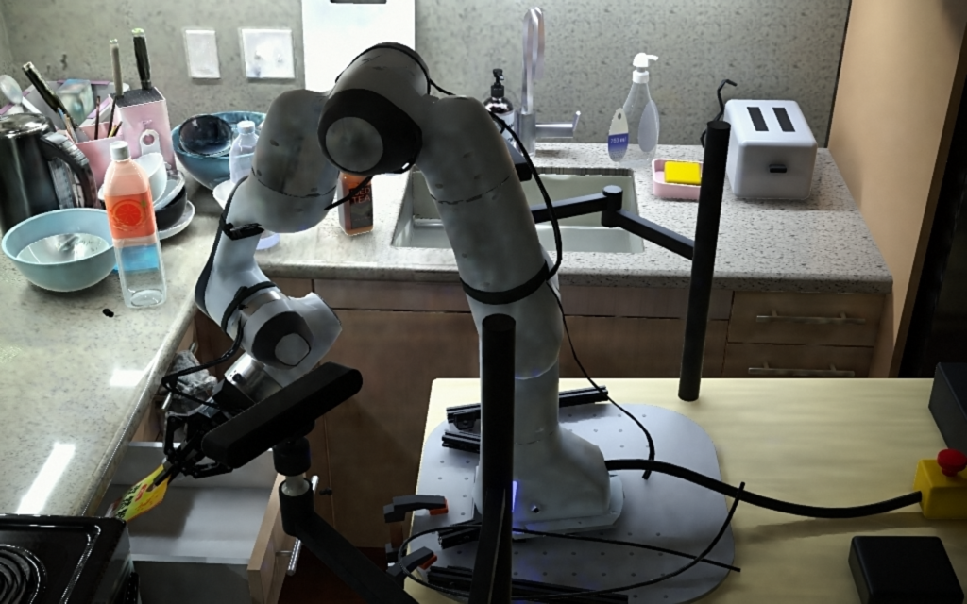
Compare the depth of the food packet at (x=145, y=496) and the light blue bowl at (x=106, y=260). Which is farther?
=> light blue bowl
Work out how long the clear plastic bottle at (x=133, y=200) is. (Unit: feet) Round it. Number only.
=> 1
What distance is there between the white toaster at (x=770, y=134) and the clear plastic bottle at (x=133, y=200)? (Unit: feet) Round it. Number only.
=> 4
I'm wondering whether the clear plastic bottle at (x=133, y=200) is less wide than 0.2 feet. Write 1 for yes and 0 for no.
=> 0
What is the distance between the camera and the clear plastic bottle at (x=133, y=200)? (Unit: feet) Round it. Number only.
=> 6
